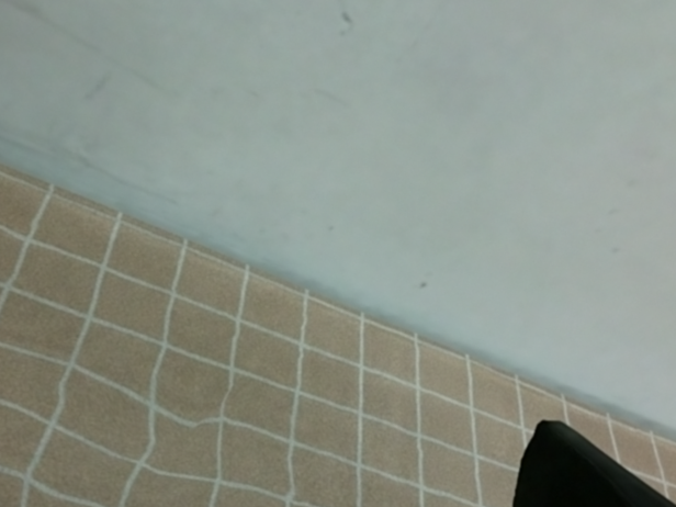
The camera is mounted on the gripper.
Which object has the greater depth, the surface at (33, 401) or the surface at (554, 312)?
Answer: surface at (554, 312)
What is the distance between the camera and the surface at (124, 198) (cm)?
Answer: 48.7
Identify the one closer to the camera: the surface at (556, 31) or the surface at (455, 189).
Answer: surface at (556, 31)
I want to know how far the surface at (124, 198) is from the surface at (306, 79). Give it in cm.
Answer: 15.6
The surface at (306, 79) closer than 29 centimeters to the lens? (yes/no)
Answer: No.
